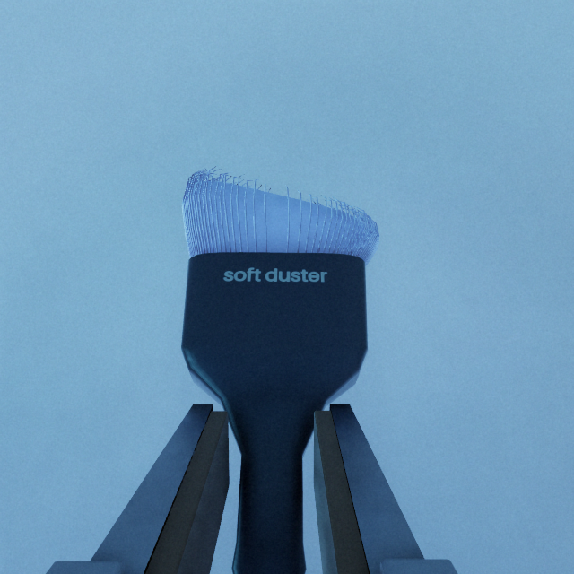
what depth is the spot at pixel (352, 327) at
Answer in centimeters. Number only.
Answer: 10.2
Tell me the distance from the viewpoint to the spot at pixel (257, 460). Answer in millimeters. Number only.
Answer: 89
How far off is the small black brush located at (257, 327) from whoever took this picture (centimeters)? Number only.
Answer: 10.1
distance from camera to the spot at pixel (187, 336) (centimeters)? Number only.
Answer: 10.1
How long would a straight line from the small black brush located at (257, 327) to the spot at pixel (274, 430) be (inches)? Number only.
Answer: 0.9
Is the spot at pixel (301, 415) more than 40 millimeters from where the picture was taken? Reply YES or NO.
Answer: YES
